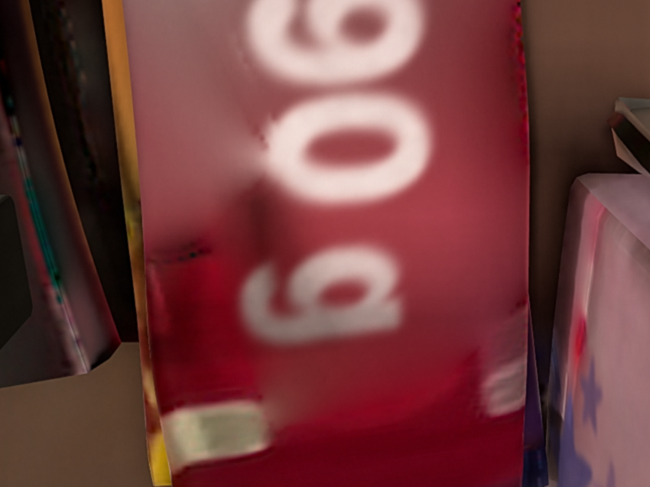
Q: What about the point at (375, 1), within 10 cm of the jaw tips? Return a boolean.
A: True
